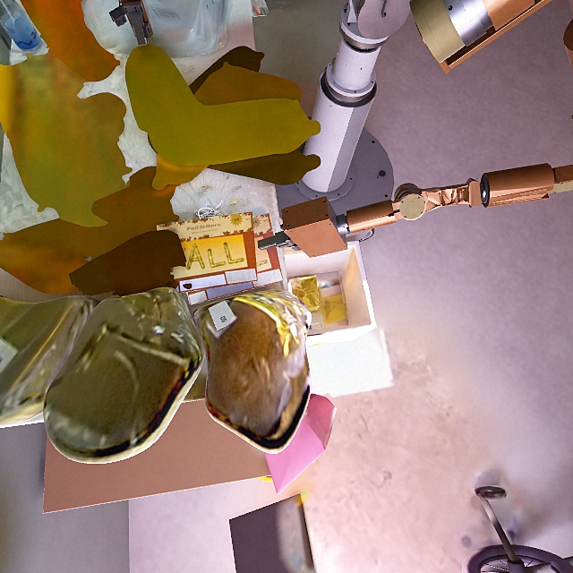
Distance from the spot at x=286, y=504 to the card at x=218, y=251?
Straight line: 109.0cm.
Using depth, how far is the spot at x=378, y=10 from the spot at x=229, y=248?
Somewhere around 57.1cm.
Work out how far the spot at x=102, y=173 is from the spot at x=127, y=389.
Straight line: 50.4cm.
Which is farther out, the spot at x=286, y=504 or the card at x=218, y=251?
The spot at x=286, y=504 is farther.
